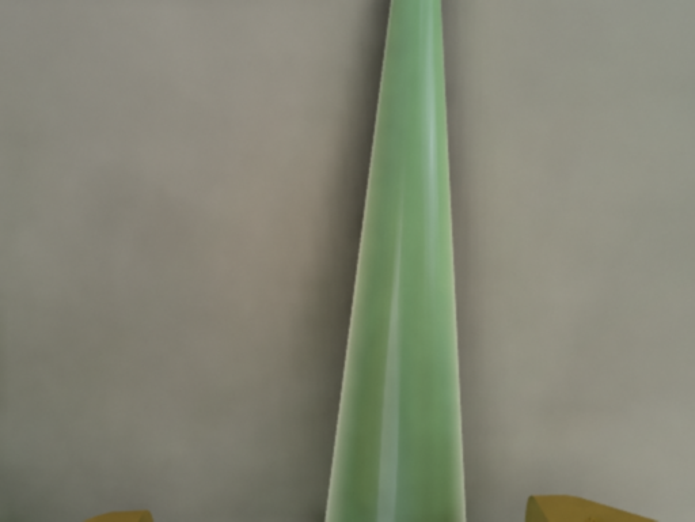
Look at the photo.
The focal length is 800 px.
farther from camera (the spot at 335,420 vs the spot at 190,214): The spot at 335,420.
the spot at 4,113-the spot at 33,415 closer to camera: The spot at 4,113.
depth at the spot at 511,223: 83 mm.
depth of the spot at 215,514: 113 mm.
